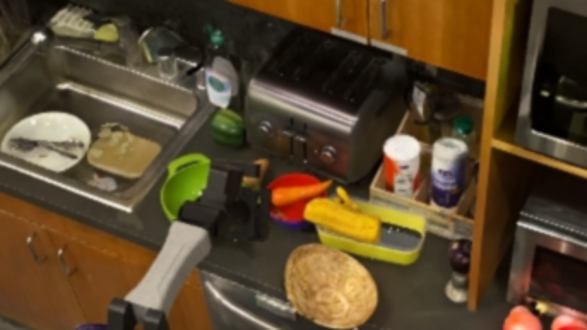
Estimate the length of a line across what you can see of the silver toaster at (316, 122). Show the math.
Actual size: about 30.1 cm
Edges: (299, 166), (348, 44)
Size in pixels = sqrt((348 - 299)^2 + (166 - 44)^2) = 131 px
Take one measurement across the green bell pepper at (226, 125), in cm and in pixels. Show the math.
Actual size: about 9.1 cm
Edges: (225, 107), (229, 146)
Size in pixels = sqrt((229 - 225)^2 + (146 - 107)^2) = 39 px
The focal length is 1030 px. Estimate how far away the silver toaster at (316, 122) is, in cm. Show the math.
Depth = focal length * actual size / size in pixels = 1030 * 30.1 / 131 = 236.7 cm
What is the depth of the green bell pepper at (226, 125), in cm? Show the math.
Depth = focal length * actual size / size in pixels = 1030 * 9.1 / 39 = 240.3 cm
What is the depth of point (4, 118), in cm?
262.0
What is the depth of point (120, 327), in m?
1.64
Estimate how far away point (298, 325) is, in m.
2.31
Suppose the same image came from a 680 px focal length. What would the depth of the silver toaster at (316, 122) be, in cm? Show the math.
Depth = focal length * actual size / size in pixels = 680 * 30.1 / 131 = 156.2 cm
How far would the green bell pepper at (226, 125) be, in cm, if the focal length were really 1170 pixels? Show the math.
Depth = focal length * actual size / size in pixels = 1170 * 9.1 / 39 = 273.0 cm
